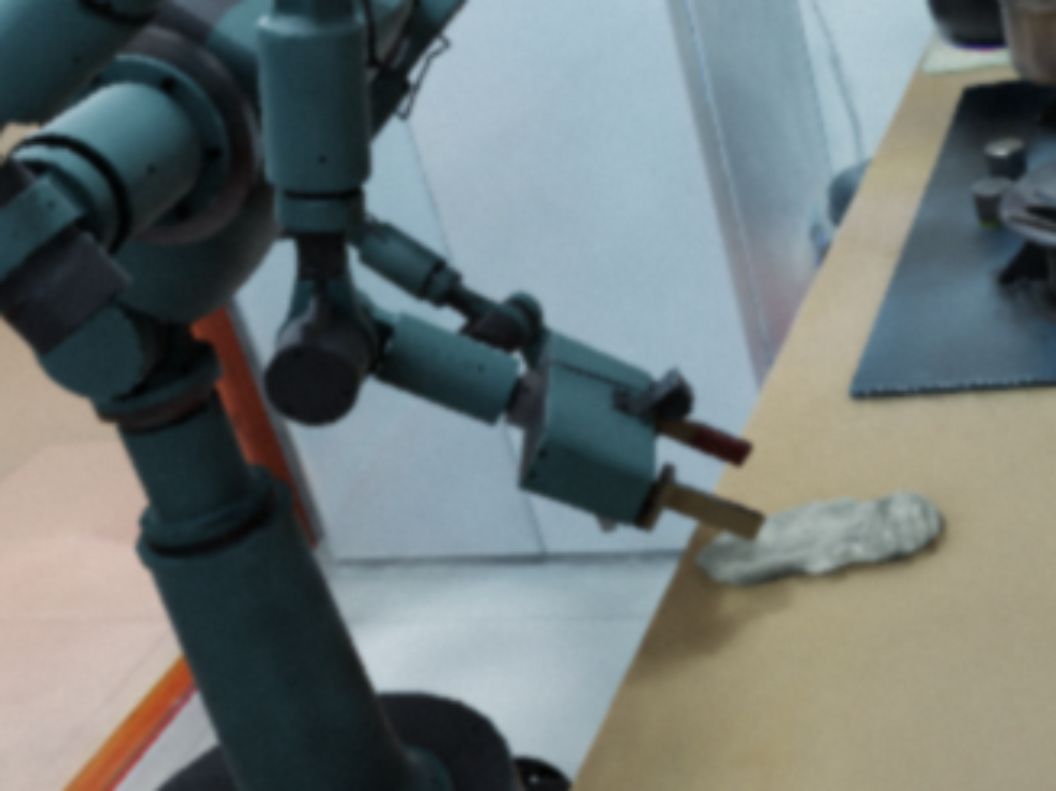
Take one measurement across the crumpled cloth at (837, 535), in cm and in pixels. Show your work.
Actual size ≈ 16.1 cm
Opposite edges: (701, 565), (939, 513)
Apparent size = √((939 − 701)² + (565 − 513)²) = 244 px
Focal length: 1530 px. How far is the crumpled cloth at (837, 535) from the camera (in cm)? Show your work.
Depth = focal length × actual size / apparent size = 1530 × 16.1 / 244 = 101.0 cm
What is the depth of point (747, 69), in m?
2.365
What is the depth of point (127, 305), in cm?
135.1
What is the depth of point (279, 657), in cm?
151.2
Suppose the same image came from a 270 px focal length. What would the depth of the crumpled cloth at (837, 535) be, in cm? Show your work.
Depth = focal length × actual size / apparent size = 270 × 16.1 / 244 = 17.8 cm
